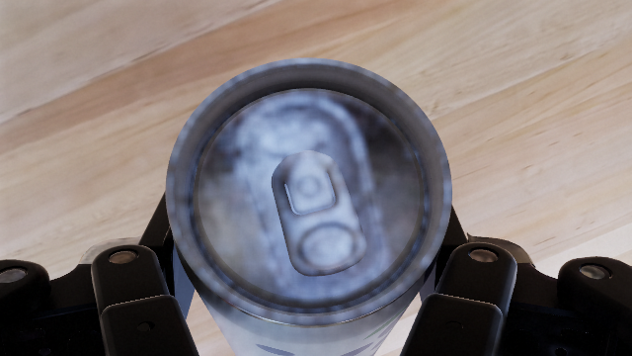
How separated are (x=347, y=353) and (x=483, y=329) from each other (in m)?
0.05

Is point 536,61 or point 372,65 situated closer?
point 372,65

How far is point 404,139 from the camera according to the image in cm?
13.2

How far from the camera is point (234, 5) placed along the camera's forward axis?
29.3 centimetres

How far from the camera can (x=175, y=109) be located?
0.32 m

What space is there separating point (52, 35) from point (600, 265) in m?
0.23

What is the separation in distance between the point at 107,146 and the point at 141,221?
0.05 meters

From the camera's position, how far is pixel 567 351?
12.3 centimetres

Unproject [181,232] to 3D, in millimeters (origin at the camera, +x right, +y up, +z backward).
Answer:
(-23, -9, -121)

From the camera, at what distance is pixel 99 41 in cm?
28.7

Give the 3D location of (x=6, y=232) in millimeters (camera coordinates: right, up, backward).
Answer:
(-149, -26, -341)

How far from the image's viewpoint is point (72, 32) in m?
0.28

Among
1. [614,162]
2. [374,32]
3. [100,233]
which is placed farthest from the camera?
[614,162]

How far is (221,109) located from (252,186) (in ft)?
0.06

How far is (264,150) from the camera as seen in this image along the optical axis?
0.13 meters

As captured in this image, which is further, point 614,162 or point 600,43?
point 614,162

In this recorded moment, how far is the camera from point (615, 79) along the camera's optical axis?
0.39 meters

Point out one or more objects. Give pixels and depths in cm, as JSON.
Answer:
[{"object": "can", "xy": [315, 223], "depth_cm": 12.3}]
